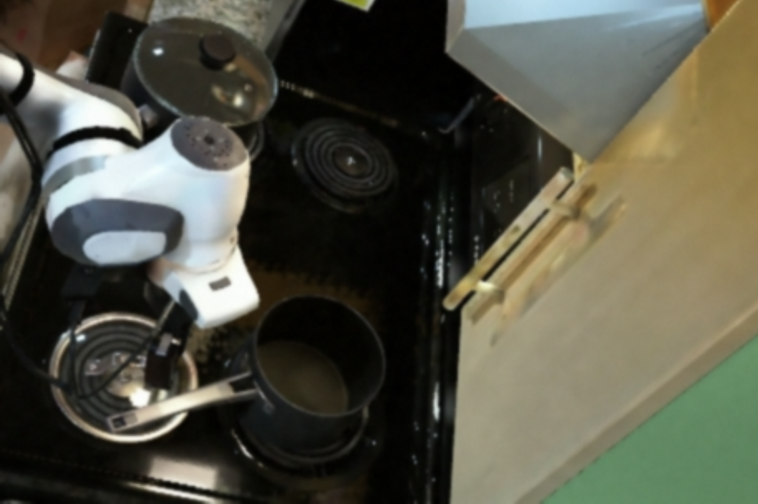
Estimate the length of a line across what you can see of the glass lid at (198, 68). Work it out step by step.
True size ≈ 20.4 cm
Edge pixels: (134, 55), (276, 84)
Apparent size = sqrt((276 - 134)^2 + (84 - 55)^2) = 145 px
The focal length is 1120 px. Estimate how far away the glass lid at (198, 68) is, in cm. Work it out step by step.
Distance from the camera = focal length * true size / apparent size = 1120 * 20.4 / 145 = 157.6 cm
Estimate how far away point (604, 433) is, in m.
0.734
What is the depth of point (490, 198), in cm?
163.7
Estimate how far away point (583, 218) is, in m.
0.866
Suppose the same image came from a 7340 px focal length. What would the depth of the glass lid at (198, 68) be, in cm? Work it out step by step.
Distance from the camera = focal length * true size / apparent size = 7340 * 20.4 / 145 = 1032.7 cm
